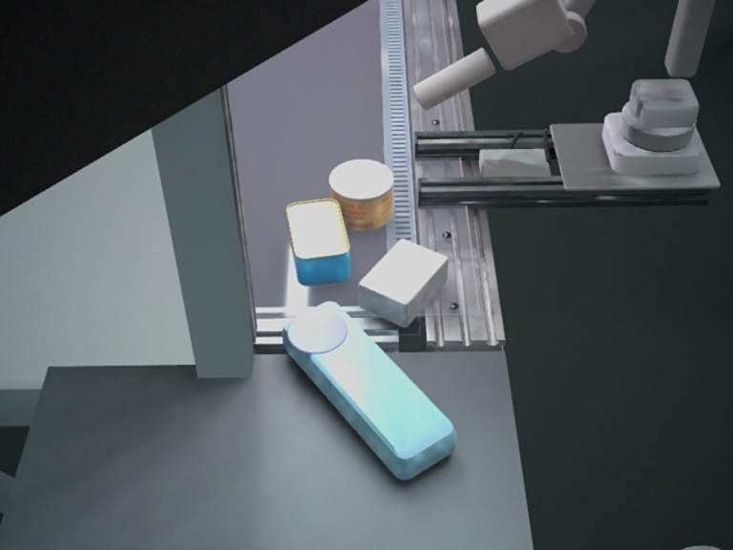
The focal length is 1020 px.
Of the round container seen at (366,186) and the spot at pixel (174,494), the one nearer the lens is the spot at pixel (174,494).
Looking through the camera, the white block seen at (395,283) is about 116.1 cm away.
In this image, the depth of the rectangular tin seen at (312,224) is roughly 123.3 cm.
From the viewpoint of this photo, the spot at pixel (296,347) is 109.2 cm away.
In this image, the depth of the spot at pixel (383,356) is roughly 108.1 cm.
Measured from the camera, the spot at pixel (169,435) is 106.7 cm away.
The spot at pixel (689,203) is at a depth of 132.7 cm.
